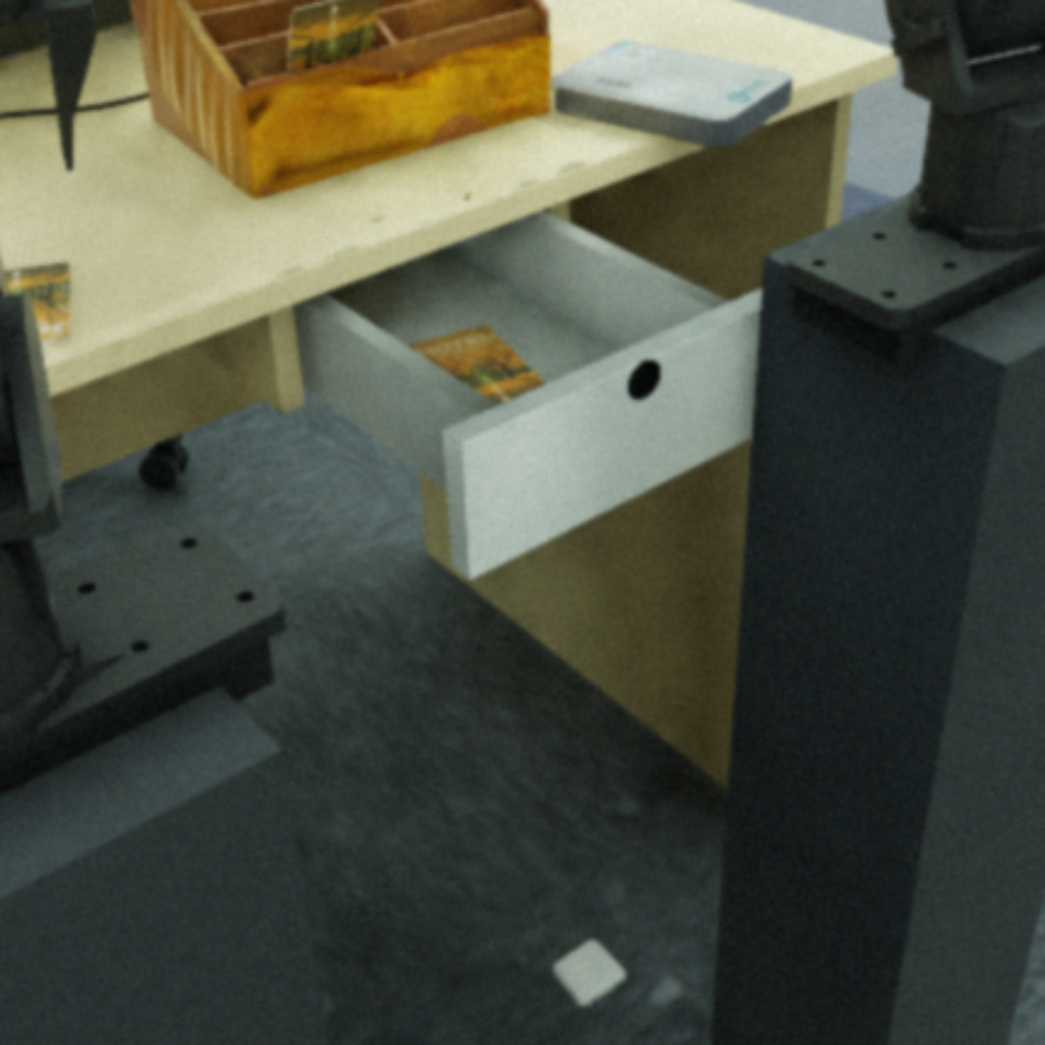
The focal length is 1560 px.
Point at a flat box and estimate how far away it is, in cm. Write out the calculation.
Position in the image: (649, 81)
Edges: (561, 73), (776, 114)
Size in pixels = sqrt((776 - 561)^2 + (114 - 73)^2) = 219 px
Actual size: about 13.2 cm
Distance from the camera = focal length * actual size / size in pixels = 1560 * 13.2 / 219 = 94.0 cm
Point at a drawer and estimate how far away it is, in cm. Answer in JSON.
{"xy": [522, 485], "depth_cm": 73.3}
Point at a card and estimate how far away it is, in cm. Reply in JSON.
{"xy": [359, 13], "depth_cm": 85.3}
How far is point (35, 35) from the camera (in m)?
1.082
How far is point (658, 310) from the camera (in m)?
0.835
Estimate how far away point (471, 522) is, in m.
0.723
